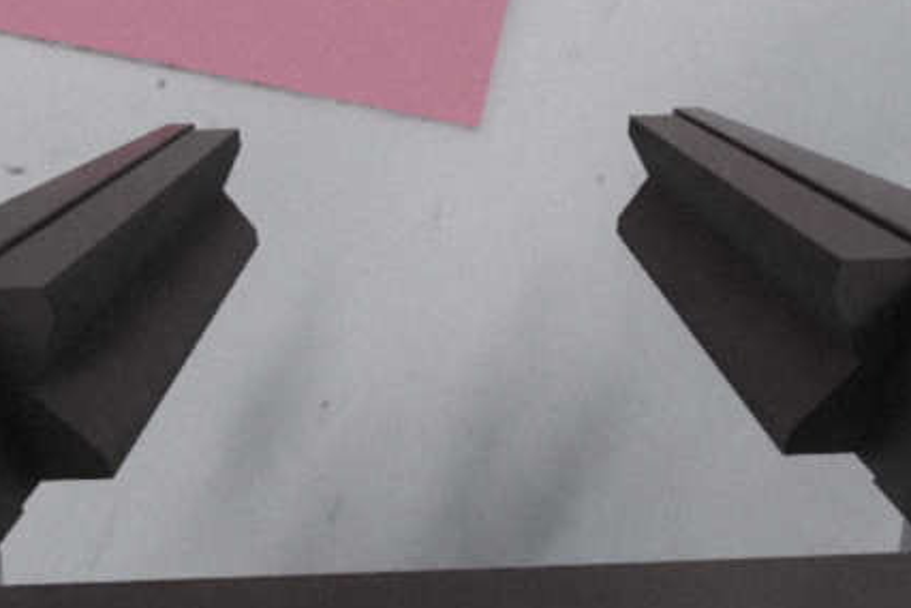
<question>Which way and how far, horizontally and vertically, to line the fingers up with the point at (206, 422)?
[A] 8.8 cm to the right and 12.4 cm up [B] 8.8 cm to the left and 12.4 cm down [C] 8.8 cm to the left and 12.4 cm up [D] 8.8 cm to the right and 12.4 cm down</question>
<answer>[B] 8.8 cm to the left and 12.4 cm down</answer>
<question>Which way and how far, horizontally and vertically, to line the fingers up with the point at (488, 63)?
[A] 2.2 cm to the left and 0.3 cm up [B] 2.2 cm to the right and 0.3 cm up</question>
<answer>[B] 2.2 cm to the right and 0.3 cm up</answer>
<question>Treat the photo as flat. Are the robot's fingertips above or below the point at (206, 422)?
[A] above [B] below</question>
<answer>[A] above</answer>
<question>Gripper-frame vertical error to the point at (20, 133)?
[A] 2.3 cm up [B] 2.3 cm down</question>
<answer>[B] 2.3 cm down</answer>
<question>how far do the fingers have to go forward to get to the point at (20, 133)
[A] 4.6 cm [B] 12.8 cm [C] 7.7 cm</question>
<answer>[B] 12.8 cm</answer>
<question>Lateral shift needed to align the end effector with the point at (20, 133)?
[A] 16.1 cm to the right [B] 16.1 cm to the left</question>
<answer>[B] 16.1 cm to the left</answer>
